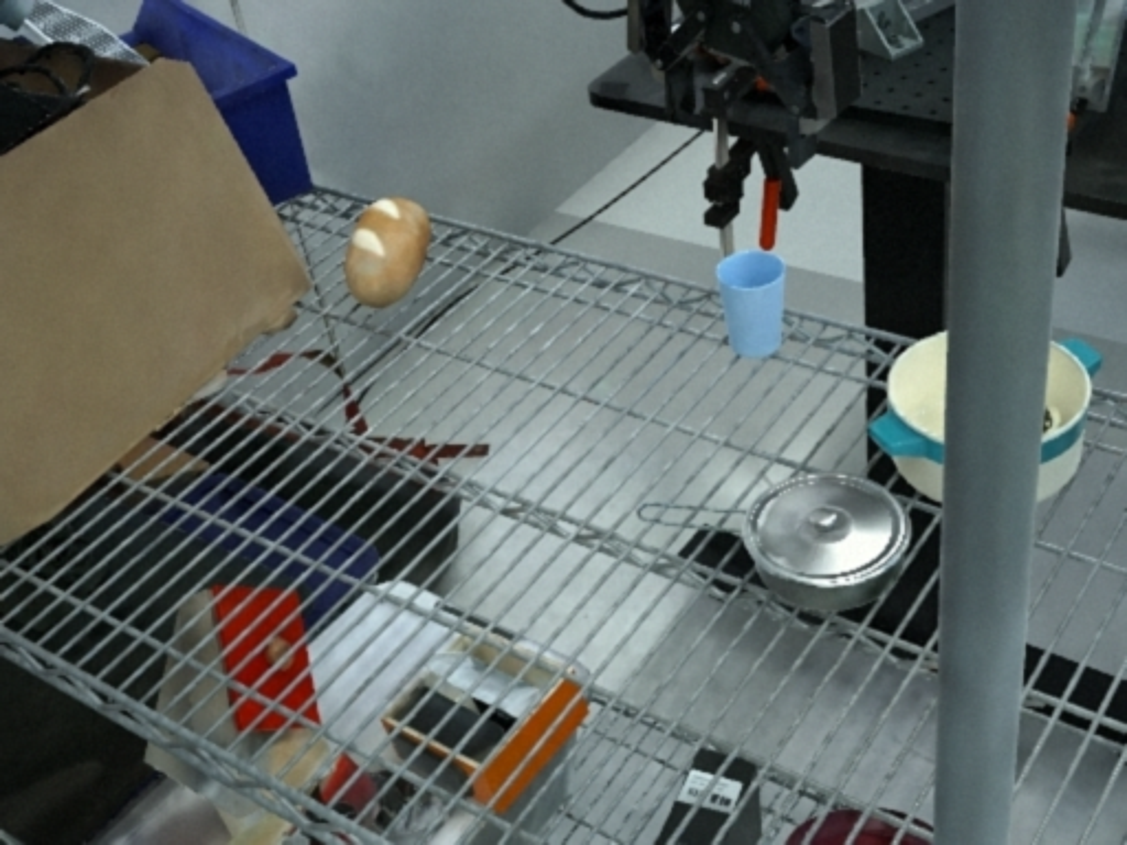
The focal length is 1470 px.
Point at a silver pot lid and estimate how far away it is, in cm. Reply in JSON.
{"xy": [822, 507], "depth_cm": 89.3}
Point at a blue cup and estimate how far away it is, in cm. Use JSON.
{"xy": [753, 311], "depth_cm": 105.2}
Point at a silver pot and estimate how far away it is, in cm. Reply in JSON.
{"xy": [817, 597], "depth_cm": 86.8}
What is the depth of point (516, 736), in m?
1.287
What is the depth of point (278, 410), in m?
1.123
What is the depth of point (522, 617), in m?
1.926
